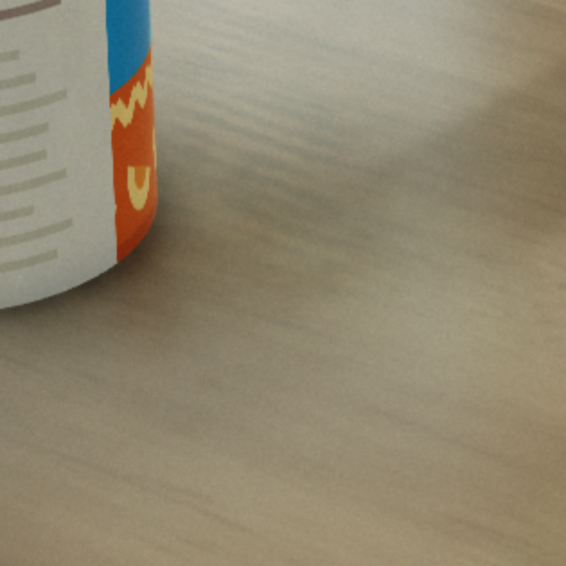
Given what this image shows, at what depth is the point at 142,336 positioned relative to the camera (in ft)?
1.449

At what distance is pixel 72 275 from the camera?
452 mm

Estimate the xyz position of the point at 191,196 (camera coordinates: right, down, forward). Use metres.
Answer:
(-0.014, -0.014, 0.476)

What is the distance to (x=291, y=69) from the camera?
1.680ft

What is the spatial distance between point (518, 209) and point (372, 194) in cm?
2.3

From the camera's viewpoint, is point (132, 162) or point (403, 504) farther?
point (132, 162)

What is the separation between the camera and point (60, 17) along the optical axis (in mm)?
430

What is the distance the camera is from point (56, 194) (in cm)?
44.4

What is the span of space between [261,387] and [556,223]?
0.063 meters

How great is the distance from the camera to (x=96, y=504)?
0.407m

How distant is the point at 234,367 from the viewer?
43.4cm

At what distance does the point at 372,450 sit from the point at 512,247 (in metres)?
0.058

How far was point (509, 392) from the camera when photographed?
42.7 centimetres

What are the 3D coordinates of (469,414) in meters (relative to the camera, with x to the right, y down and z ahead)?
(0.026, 0.018, 0.423)

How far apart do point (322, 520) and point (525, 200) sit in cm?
9.0

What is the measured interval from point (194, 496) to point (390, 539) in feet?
0.092

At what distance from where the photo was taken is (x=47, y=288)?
45.0 centimetres

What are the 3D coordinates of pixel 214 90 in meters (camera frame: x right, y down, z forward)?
(-0.011, -0.032, 0.506)

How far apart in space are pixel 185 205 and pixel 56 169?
0.122 ft
